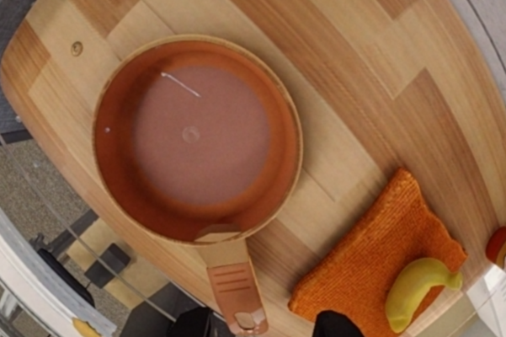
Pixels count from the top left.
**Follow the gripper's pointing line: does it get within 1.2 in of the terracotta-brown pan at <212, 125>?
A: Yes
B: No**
B

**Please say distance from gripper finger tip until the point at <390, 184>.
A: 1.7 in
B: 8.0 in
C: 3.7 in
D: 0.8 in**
C

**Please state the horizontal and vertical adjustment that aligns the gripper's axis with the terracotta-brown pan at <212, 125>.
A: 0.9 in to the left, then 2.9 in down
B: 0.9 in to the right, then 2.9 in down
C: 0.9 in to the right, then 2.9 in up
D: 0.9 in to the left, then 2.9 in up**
D

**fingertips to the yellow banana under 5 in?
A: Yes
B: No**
A

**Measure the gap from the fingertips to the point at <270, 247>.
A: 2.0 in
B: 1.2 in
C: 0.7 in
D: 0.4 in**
A

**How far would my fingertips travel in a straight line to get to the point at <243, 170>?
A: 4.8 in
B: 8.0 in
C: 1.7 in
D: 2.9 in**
D

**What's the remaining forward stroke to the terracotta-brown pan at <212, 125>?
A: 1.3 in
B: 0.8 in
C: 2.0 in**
C

